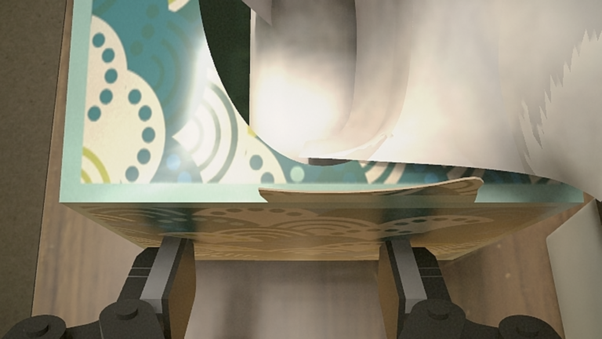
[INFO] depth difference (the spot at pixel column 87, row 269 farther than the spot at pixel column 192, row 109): 15.4 centimeters
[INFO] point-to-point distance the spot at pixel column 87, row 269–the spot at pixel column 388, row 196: 19.8 centimeters
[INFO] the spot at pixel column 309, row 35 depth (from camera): 18.9 centimeters
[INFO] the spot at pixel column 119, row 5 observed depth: 15.9 centimeters
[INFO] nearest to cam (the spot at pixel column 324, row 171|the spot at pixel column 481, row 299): the spot at pixel column 324, row 171
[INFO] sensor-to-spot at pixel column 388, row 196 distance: 14.6 centimeters
